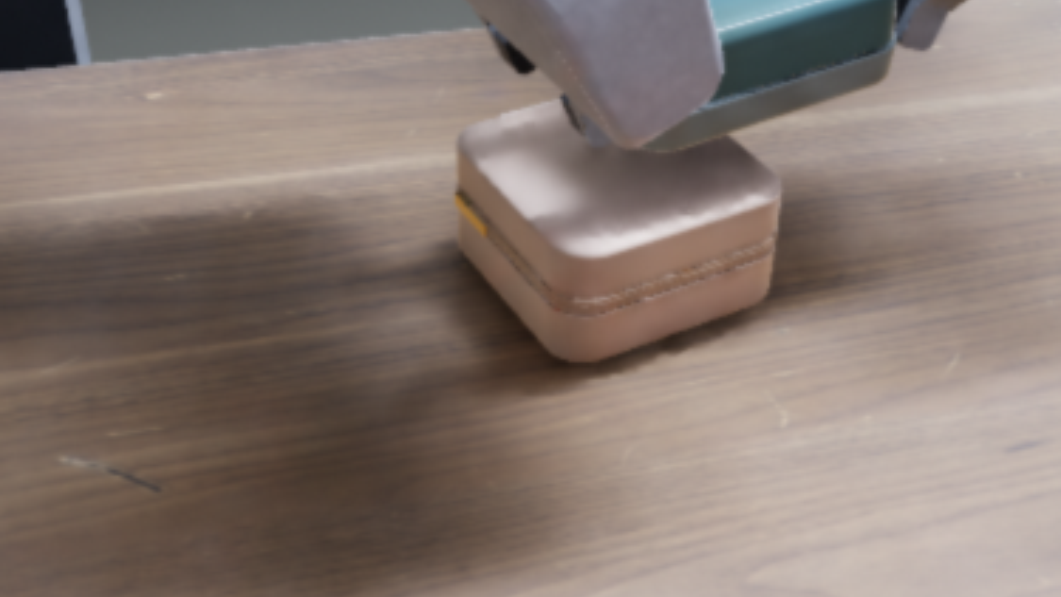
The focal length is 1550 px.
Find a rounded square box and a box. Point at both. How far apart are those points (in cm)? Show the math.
Rounded square box: pixel (694, 213), depth ≈ 55.1 cm
Box: pixel (725, 108), depth ≈ 53.8 cm
Difference across the image ≈ 3.7 cm
Depth difference = 55.1 - 53.8 = 1.3 cm
Straight-line distance = √(difference across the image² + depth difference²) = √(3.7² + 1.3²) = 3.9 cm
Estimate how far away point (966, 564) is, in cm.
49.3
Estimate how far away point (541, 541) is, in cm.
49.1
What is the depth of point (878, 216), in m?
0.644
